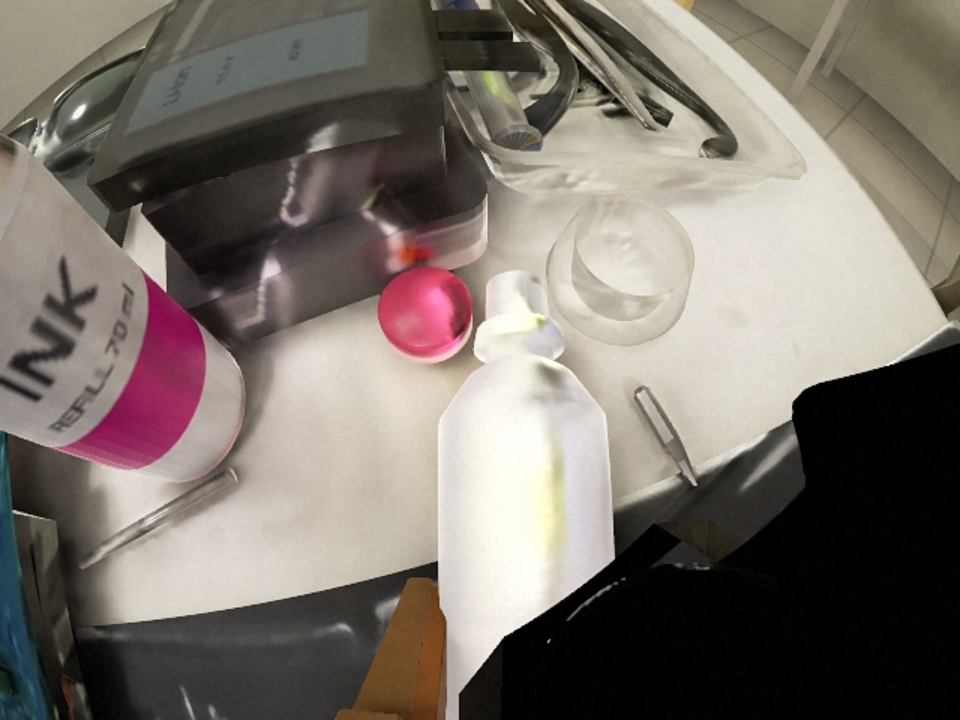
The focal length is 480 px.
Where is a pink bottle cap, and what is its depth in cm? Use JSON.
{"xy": [419, 327], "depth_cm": 10.6}
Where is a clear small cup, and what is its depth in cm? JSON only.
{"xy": [624, 246], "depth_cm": 12.2}
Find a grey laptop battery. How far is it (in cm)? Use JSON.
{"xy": [351, 78], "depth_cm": 7.2}
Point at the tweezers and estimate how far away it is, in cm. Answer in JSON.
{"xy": [618, 86], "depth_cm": 12.7}
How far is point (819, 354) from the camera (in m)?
0.11
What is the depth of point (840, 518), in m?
0.01
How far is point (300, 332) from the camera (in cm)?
11.7
